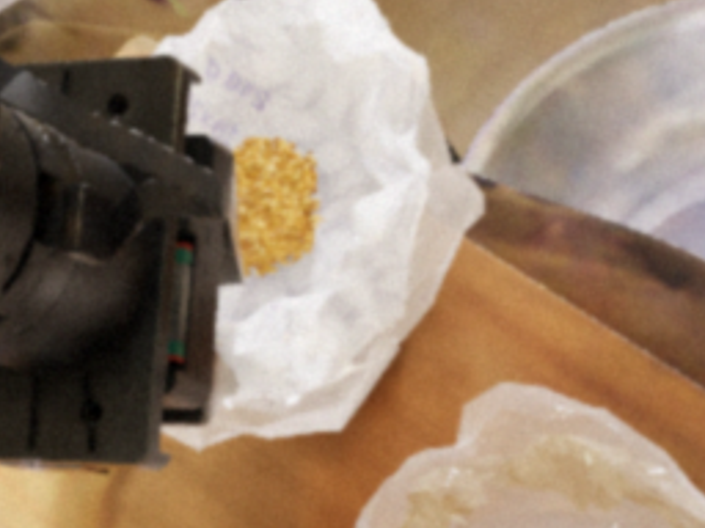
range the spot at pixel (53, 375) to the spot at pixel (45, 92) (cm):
11.4
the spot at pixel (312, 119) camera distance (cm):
62.9
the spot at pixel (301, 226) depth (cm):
60.4
